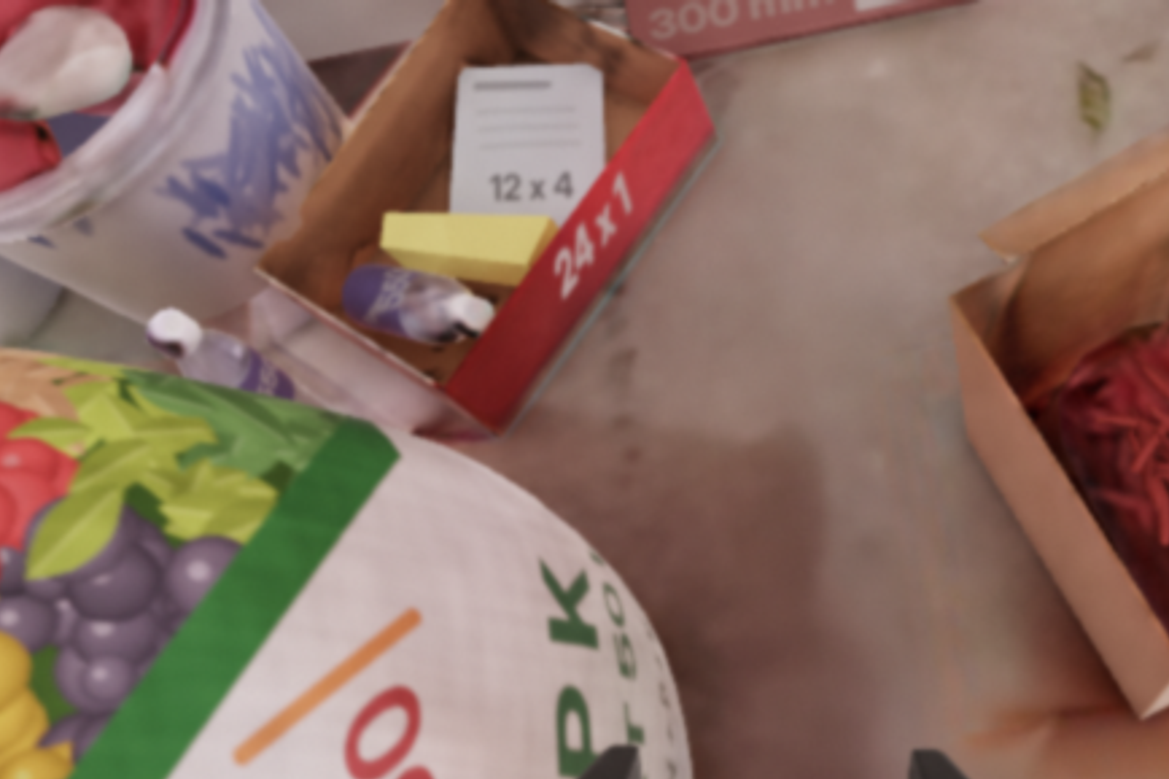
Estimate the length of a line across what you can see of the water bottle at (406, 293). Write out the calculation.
Physical span ≈ 5.7 cm
Edge pixels: (396, 336), (413, 270)
Span in pixels = sqrt((413 - 396)^2 + (336 - 270)^2) = 68 px
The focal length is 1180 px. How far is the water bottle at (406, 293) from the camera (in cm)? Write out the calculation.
Depth = focal length * physical span / span in pixels = 1180 * 5.7 / 68 = 98.9 cm
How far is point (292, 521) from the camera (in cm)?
46.6
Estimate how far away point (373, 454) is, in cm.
52.4
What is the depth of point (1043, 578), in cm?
85.2
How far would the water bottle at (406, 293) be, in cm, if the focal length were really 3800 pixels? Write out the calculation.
Depth = focal length * physical span / span in pixels = 3800 * 5.7 / 68 = 318.5 cm
